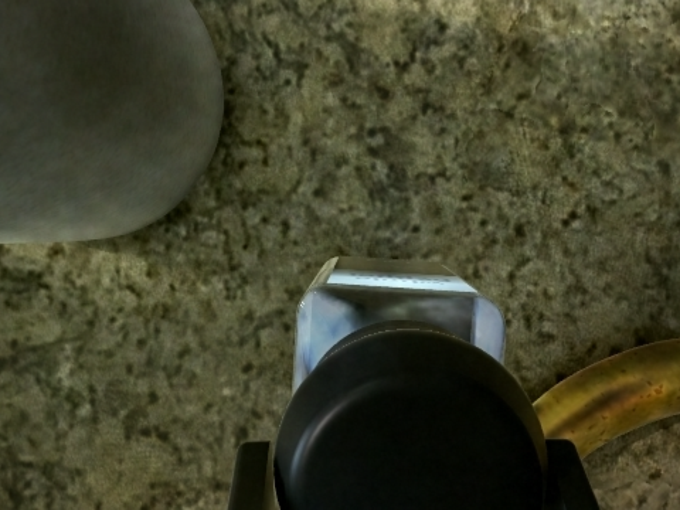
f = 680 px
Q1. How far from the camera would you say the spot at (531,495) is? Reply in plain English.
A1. Depth: 0.116 m.

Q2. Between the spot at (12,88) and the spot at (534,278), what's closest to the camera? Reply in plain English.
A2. It looks like the spot at (12,88) is nearer.

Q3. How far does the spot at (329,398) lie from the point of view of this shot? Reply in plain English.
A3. Somewhere near 0.118 m.

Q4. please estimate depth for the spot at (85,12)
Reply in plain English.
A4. The spot at (85,12) sits about 0.173 m away.

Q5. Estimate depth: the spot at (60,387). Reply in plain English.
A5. Close to 0.345 m.

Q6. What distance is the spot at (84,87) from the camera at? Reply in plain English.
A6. I'd estimate 0.182 m.

